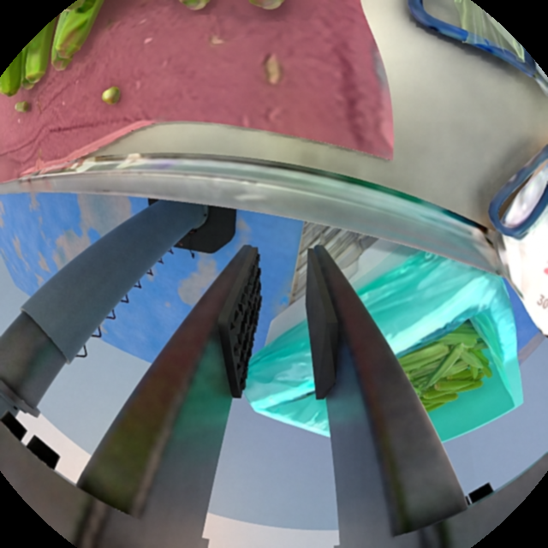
Give the depth of the spot at pixel (300,337) relative to the camera. (Unit: centimeters)
27.8 cm
Please tell me the depth of the spot at pixel (331,35) as seen from the camera. (Unit: centimeters)
6.8 cm
What's the distance from my viewpoint to the spot at pixel (429,124)? (Unit: centimeters)
8.6 cm
By what amount is the spot at pixel (301,282) deeper than the spot at pixel (348,87)? (Unit: centimeters)
42.9 cm
which is nearer, the spot at pixel (511,328) or the spot at pixel (227,109)
The spot at pixel (227,109)
